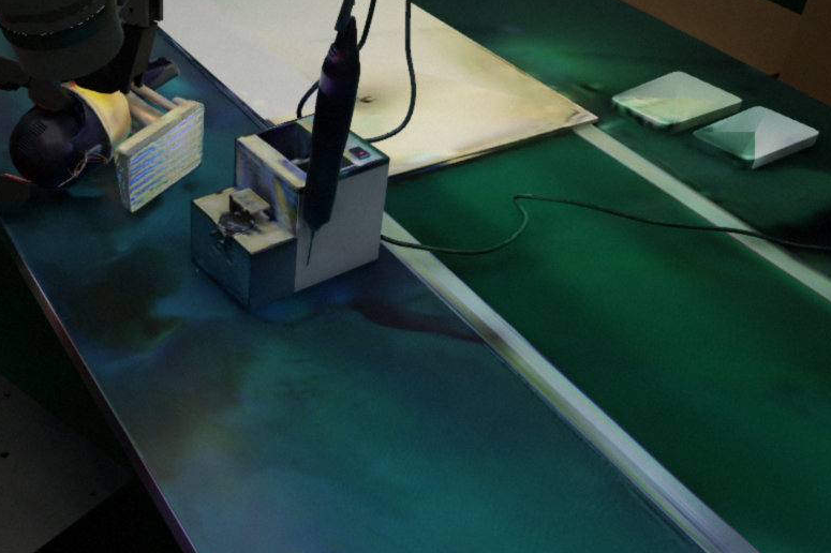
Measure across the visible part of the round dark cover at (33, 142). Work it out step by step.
Physical span ≈ 8.1 cm
Edge pixels: (10, 135), (69, 154)
Span in the image = sqrt((69 - 10)^2 + (154 - 135)^2) = 62 px
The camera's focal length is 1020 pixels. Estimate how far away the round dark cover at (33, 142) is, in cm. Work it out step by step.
Depth = focal length * physical span / span in the image = 1020 * 8.1 / 62 = 133.3 cm
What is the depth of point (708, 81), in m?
1.705
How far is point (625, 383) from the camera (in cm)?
110.8
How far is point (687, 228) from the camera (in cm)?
135.2
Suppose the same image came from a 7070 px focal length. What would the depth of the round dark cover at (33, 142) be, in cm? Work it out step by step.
Depth = focal length * physical span / span in the image = 7070 * 8.1 / 62 = 923.7 cm
